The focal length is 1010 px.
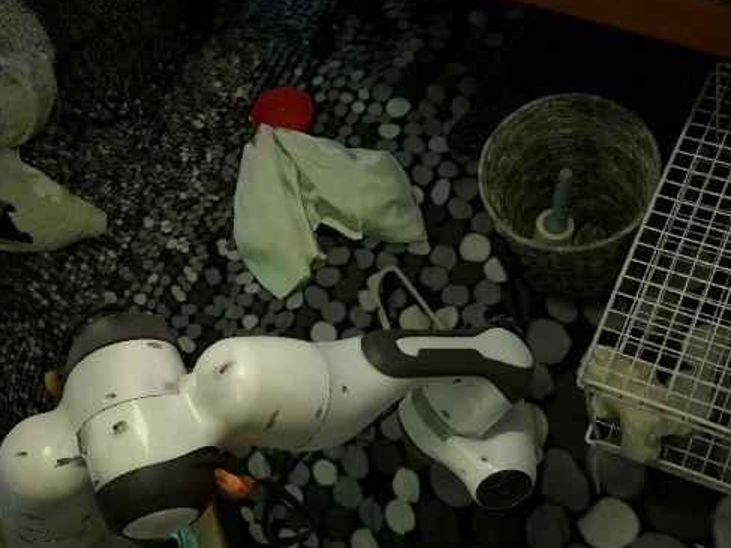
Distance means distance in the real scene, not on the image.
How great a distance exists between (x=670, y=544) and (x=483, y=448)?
489mm

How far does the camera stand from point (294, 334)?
1725mm

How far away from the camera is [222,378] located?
0.928 m

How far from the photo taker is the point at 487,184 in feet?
5.172

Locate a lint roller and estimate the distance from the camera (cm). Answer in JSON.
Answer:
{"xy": [559, 225], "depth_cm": 165.2}

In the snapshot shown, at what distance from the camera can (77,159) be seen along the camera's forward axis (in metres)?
2.035

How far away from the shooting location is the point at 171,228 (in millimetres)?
1902

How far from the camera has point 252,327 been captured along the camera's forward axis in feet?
5.798

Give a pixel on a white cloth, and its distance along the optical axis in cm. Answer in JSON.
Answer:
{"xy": [282, 175], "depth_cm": 184.3}

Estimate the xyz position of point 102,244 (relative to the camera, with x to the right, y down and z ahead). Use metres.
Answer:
(-0.491, -0.055, 1.913)

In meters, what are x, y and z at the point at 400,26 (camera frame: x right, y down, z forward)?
(0.071, -0.501, 2.045)

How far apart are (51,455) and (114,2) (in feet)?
4.540

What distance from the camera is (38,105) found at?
1963 mm

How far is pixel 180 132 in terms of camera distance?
202.3 cm

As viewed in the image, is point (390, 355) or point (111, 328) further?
point (390, 355)

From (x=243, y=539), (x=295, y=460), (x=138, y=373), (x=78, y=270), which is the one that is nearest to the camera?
(x=138, y=373)

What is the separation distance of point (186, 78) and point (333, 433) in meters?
1.275

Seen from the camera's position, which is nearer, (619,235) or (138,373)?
(138,373)

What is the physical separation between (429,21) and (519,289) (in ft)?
2.092
